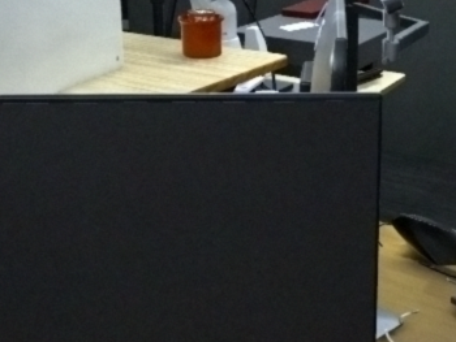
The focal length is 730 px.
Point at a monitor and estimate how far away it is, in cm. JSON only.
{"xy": [196, 225], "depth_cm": 71.4}
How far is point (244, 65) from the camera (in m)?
1.394
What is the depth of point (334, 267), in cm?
72.6
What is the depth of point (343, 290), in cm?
73.2
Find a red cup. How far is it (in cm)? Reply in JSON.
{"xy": [203, 40], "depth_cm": 142.5}
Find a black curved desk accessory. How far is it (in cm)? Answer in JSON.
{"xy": [431, 232], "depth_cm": 129.7}
